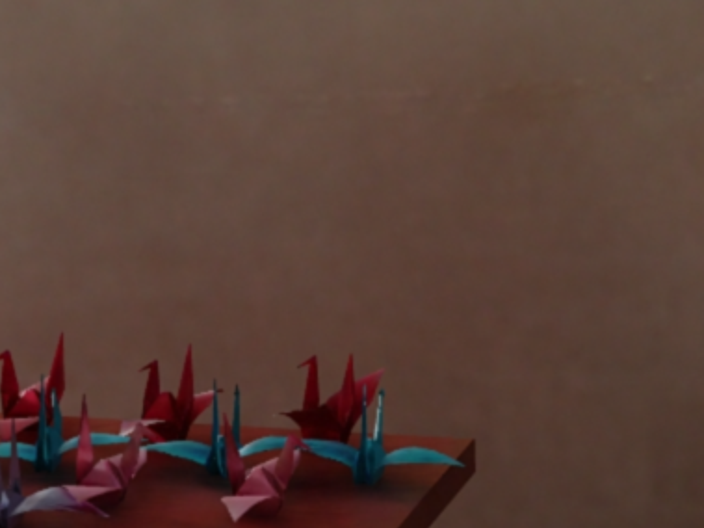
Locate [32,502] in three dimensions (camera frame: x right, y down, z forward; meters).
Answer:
(-0.188, 0.141, 2.044)

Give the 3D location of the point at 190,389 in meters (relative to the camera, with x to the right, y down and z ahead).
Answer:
(-0.103, 0.080, 2.202)

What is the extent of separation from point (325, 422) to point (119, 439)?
13.1cm

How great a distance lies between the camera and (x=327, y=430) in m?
2.19

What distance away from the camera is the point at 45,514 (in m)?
2.08

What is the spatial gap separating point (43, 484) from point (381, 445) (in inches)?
8.27

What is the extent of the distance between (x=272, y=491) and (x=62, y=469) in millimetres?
178

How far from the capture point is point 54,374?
2245 millimetres

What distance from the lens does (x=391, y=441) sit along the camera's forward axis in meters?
2.21

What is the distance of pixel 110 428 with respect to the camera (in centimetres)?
225.6

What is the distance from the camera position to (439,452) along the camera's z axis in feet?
7.16

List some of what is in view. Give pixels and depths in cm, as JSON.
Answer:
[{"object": "pink origami crane", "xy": [103, 480], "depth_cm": 208.4}]

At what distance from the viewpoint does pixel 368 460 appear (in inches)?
83.01

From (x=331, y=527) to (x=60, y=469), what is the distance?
216 mm

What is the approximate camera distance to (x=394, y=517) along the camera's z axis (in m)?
2.05
